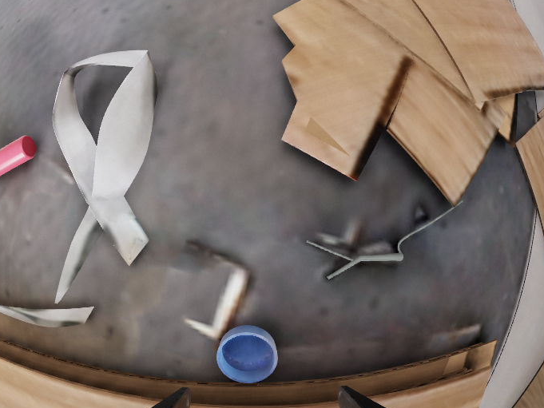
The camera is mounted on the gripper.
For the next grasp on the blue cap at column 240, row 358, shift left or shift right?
left

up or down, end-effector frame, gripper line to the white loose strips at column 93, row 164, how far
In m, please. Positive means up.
0.093

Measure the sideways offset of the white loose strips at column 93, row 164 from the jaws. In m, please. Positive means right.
-0.093

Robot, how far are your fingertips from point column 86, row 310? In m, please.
0.113

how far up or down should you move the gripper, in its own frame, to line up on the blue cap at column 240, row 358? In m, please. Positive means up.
-0.013

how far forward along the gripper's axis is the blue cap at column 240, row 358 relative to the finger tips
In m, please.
0.057

